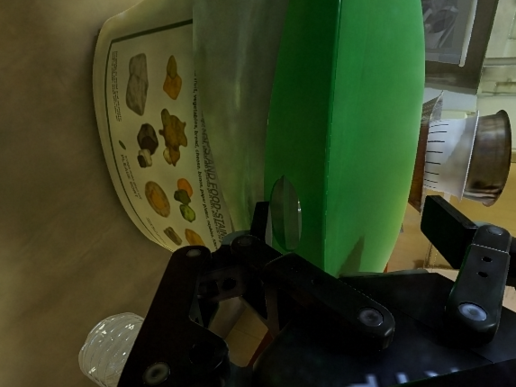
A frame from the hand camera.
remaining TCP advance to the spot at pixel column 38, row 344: 0.9 in
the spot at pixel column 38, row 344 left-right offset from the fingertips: 9.3 in left
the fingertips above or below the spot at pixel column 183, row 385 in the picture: above
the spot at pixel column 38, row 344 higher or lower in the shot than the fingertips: lower
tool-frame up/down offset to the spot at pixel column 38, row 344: 5.2 in down
